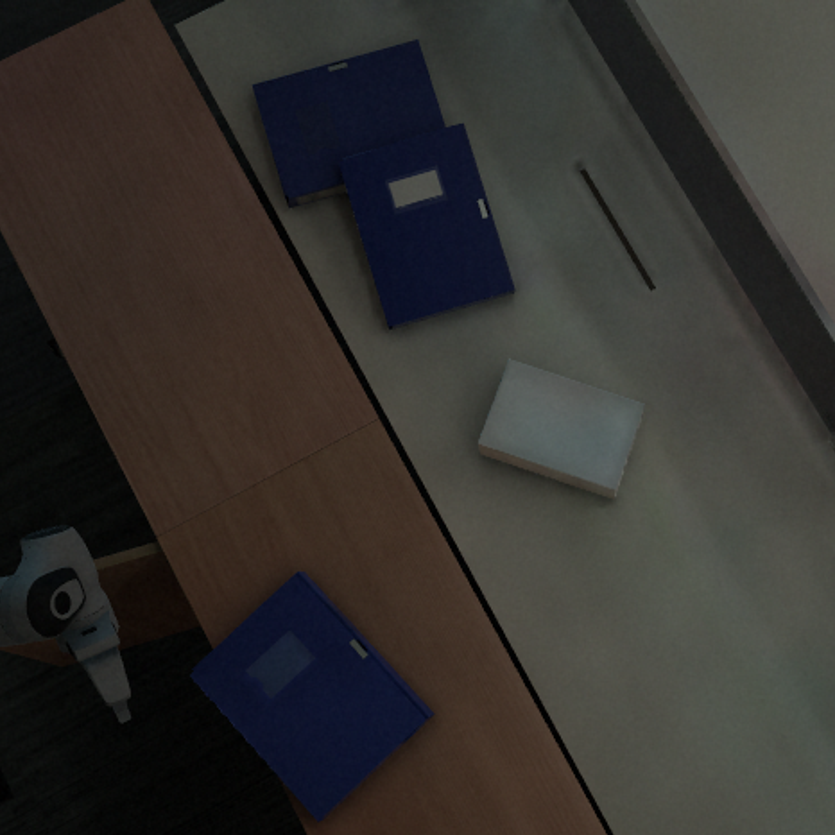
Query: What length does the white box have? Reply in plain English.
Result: Looks like 0.8 feet.
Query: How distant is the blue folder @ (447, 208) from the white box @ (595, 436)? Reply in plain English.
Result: ~1.6 feet
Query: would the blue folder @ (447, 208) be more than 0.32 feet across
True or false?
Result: True.
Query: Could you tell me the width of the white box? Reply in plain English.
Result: 0.6 feet, roughly.
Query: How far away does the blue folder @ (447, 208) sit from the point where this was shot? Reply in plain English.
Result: It's roughly 9.0 feet from the lens.
